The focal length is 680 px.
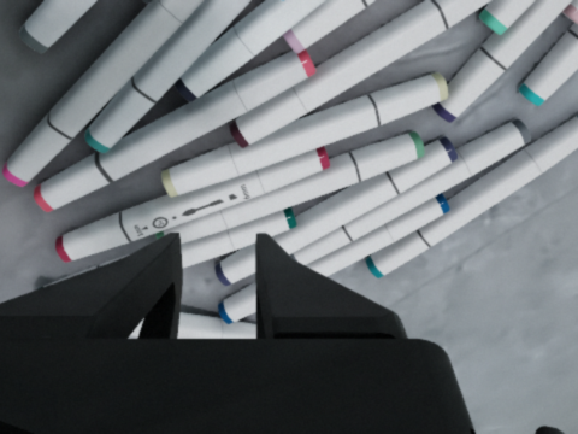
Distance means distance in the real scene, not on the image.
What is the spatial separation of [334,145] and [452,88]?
67 millimetres

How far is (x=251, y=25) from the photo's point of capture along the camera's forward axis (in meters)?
0.300

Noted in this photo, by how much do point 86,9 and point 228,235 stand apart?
145mm

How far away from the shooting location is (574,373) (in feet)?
1.873

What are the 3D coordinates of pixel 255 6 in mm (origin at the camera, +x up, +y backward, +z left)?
(96, -308, 15)

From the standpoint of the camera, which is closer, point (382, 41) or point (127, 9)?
point (127, 9)

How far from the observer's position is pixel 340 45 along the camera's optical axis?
33.1 centimetres

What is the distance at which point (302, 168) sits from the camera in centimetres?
35.4

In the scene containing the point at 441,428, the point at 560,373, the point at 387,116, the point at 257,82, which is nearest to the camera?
the point at 441,428

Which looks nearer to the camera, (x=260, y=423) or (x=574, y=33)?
(x=260, y=423)

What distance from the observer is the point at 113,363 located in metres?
0.091

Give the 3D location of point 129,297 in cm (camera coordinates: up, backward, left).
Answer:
(-1.4, -11.7, 2.8)

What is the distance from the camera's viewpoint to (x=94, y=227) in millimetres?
356

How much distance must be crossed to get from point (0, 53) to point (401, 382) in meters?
0.268

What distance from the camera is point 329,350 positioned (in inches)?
3.67

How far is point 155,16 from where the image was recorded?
0.286 metres

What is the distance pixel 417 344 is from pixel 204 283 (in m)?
0.326
